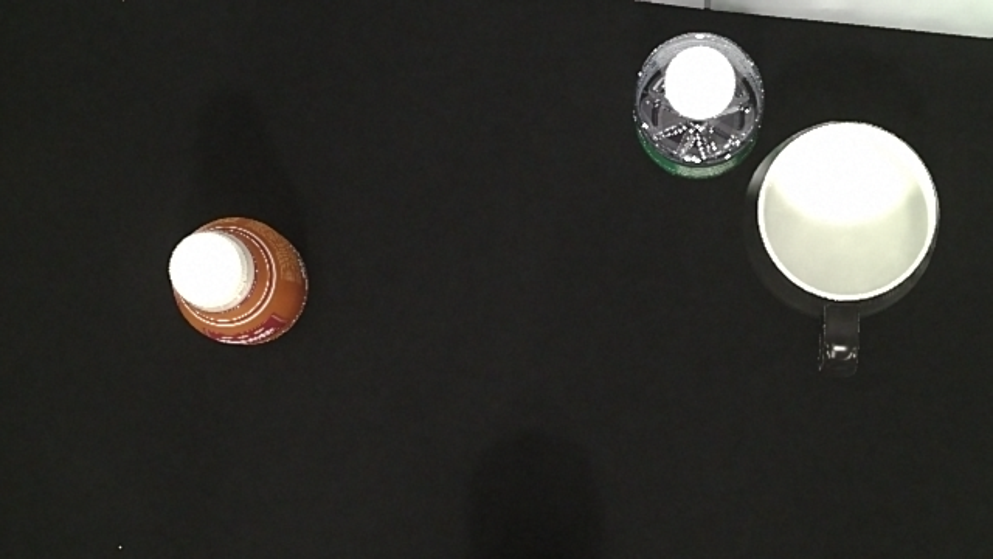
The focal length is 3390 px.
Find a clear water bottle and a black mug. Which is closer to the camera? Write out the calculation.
Clear water bottle: pixel (716, 83), depth ~ 147.8 cm
Black mug: pixel (863, 219), depth ~ 164.3 cm
Depths: 147.8 < 164.3
Closer to the camera: clear water bottle
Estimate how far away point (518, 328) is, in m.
1.66
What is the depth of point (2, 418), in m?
1.67
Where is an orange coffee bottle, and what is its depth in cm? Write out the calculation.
Position in the image: (224, 291)
Endpoints: (185, 318), (293, 246)
Span in the image = sqrt((293 - 185)**2 + (318 - 246)**2) = 130 px
Physical span ~ 6.3 cm
Distance = focal length * physical span / span in the image = 3390 * 6.3 / 130 = 164.3 cm
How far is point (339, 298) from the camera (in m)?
1.66
